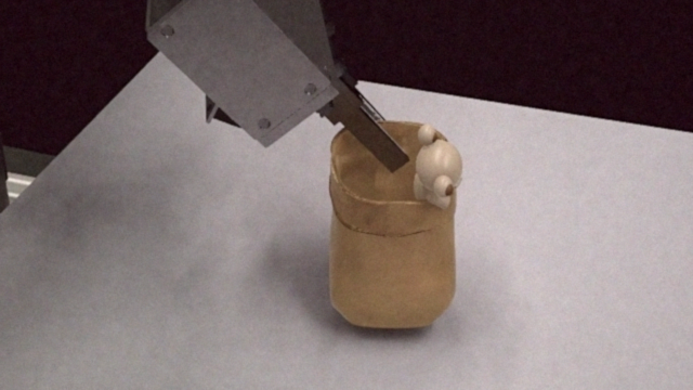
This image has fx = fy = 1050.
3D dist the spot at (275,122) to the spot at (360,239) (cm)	8.2
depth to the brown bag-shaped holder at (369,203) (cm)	48.8
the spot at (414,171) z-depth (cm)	55.9
